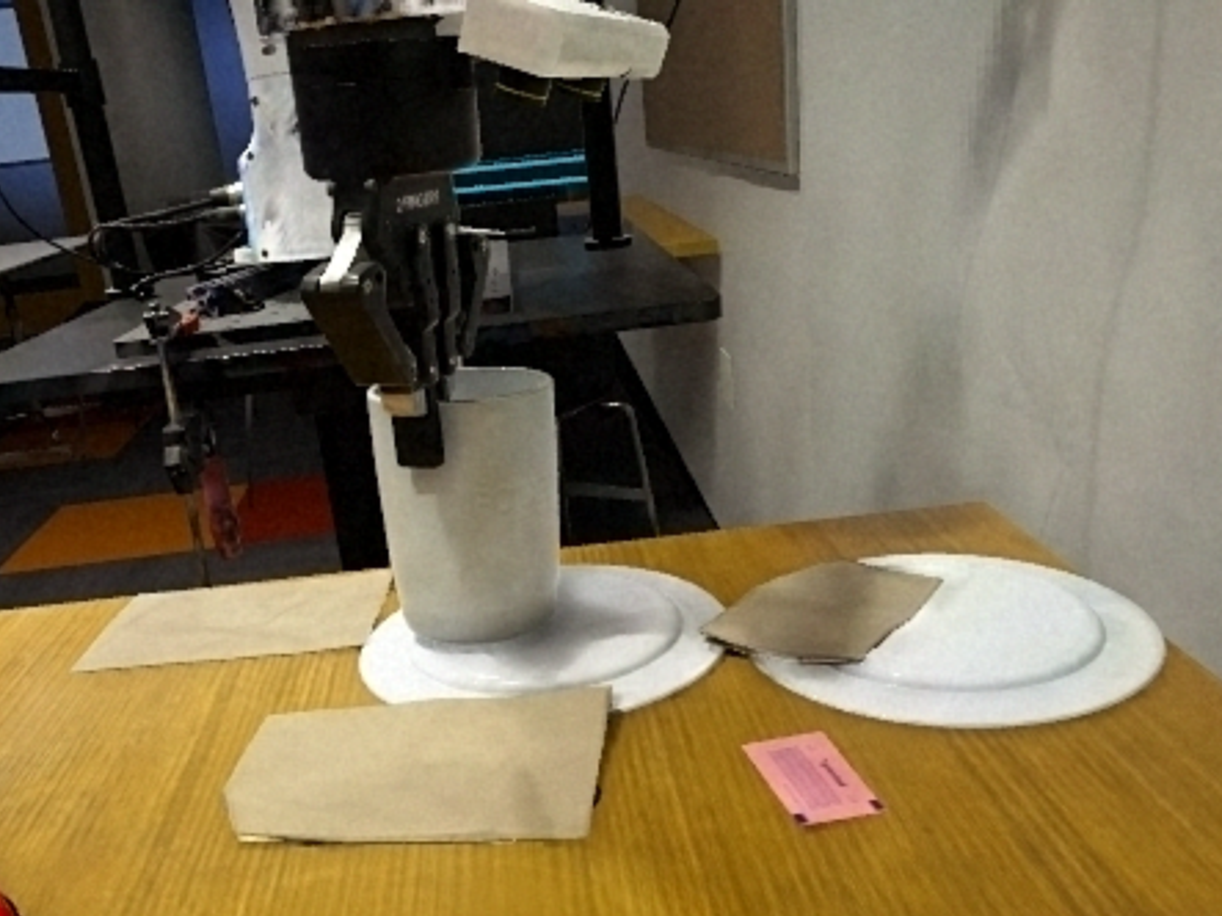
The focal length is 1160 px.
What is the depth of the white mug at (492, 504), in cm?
55.7
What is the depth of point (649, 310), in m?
0.83
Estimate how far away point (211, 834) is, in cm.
45.7
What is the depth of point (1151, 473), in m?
0.83
